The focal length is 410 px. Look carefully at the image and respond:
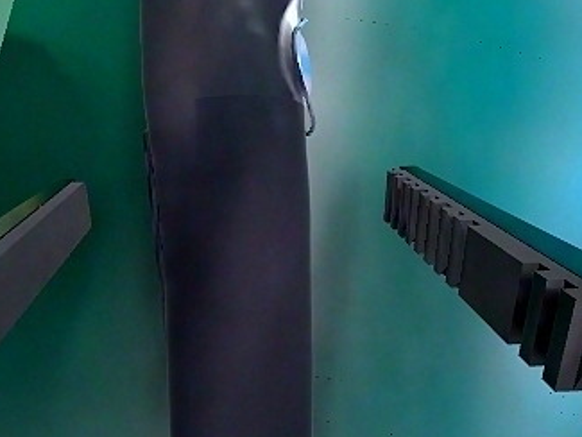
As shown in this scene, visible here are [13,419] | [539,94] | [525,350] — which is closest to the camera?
[525,350]

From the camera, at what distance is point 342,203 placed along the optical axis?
0.434ft

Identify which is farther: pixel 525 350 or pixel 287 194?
pixel 287 194

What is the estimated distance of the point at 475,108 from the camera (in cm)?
13.9

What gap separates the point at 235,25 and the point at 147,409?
11.1cm

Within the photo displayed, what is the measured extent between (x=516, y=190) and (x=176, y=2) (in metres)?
0.12

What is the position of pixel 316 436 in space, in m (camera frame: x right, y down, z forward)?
(0.005, 0.064, 0.132)

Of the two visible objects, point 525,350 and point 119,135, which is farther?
point 119,135

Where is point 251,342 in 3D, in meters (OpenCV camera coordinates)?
(-0.010, 0.026, 0.090)

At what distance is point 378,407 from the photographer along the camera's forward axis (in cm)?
13.5

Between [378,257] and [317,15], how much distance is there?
0.259 ft

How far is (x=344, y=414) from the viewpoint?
134mm

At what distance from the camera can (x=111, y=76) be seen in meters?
0.12

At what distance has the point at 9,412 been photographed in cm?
11.7

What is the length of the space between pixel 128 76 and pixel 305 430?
0.362ft

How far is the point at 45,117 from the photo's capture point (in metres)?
0.12

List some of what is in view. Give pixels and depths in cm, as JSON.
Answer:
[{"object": "black handheld screwdriver", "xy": [208, 244], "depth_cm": 8.9}]

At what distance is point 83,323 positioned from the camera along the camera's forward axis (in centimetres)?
12.0
